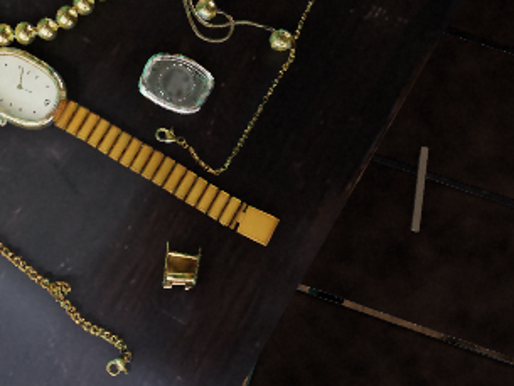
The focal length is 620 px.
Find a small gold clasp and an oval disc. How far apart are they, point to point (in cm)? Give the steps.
Small gold clasp: pixel (189, 267), depth: about 19.4 cm
Oval disc: pixel (176, 76), depth: about 19.9 cm
Offset in the image plane: about 6.1 cm
Depth offset = 19.9 - 19.4 = 0.5 cm
Straight-line distance = sqrt(offset in the image plane^2 + depth offset^2) = sqrt(6.1^2 + 0.5^2) = 6.1 cm
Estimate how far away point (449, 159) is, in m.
0.440
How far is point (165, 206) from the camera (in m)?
0.197
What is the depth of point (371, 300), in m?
0.434
